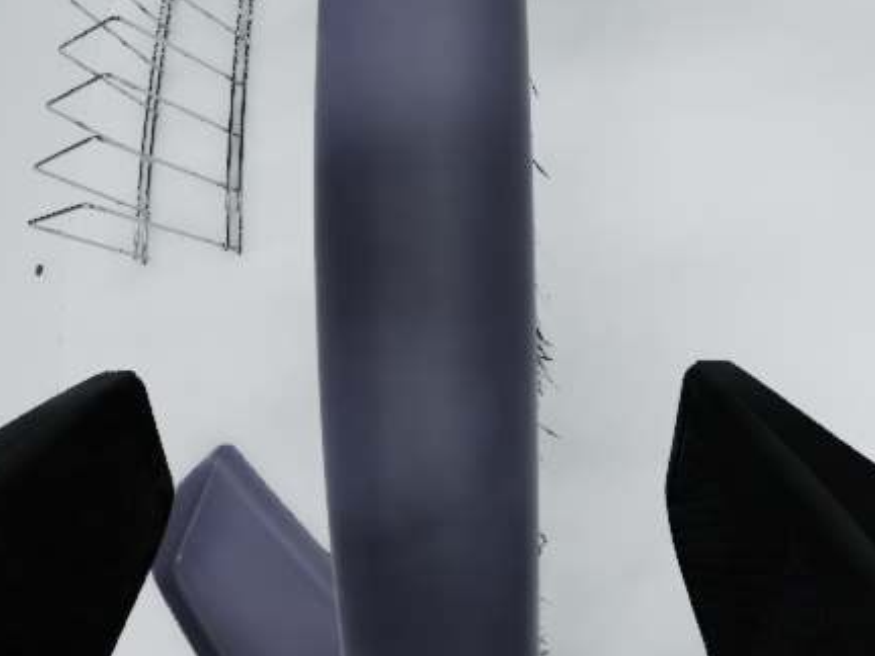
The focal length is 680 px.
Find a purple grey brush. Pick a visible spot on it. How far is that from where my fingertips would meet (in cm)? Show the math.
Where the fingertips would meet: pixel (405, 428), depth ≈ 8.5 cm
Purple grey brush: pixel (410, 189), depth ≈ 7.4 cm
Forward = object depth - fingertip depth = 7.4 - 8.5 = -1.1 cm
Right of the fingertips ≈ 0.2 cm
Down from the fingertips ≈ -2.9 cm
Distance = √(forward² + right² + down²) = √((-1.1)² + 0.2² + (-2.9)²) = 3.1 cm
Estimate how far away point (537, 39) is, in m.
0.330
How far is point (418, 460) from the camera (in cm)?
7.5
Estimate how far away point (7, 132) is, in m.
0.495
